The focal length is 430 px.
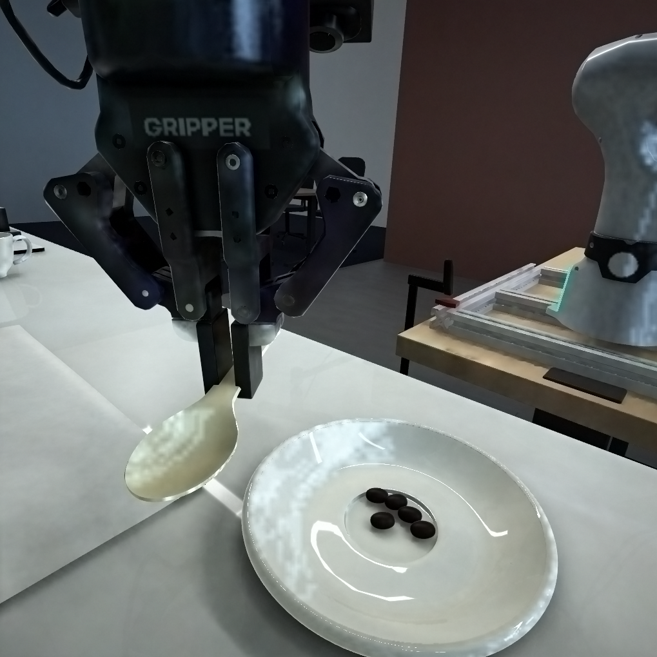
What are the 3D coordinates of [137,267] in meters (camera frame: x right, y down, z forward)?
(-0.077, -0.025, 0.174)

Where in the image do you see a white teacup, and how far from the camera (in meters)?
(7, 262), 0.507 meters

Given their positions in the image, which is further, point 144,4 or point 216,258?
point 216,258

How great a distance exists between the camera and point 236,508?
189 mm

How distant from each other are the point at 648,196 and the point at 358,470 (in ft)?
1.86

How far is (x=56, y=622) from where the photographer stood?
14.0cm

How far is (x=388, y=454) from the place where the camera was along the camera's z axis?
0.714 feet

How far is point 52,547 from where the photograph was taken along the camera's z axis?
16.3cm

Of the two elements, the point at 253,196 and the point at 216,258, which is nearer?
the point at 253,196

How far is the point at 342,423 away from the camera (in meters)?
0.22

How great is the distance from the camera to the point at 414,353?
735mm

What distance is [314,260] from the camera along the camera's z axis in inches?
6.39

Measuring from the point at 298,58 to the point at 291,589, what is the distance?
0.559ft

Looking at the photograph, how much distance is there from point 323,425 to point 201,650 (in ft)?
0.35

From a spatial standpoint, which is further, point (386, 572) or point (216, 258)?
point (216, 258)

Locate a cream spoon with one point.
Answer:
(191, 454)

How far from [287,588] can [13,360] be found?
0.28 metres

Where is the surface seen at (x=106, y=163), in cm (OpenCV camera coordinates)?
(-8.6, -6.4, 16.6)

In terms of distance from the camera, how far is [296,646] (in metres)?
0.14
